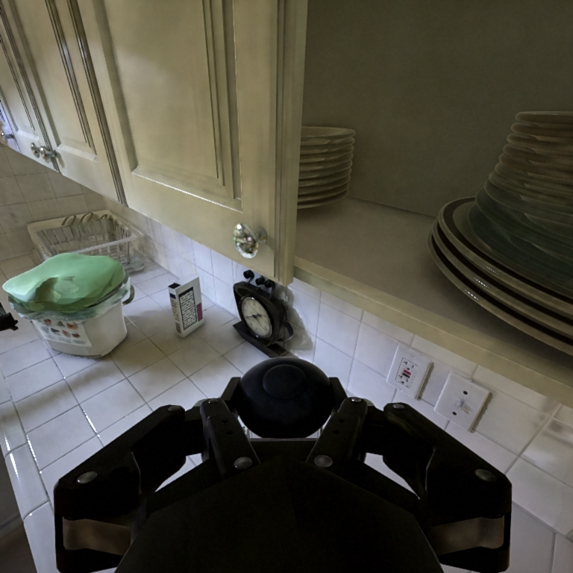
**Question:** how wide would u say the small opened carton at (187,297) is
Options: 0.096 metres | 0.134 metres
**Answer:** 0.096 metres

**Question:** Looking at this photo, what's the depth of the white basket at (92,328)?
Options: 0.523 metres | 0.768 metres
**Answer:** 0.768 metres

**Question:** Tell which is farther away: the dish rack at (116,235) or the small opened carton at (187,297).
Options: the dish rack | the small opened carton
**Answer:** the dish rack

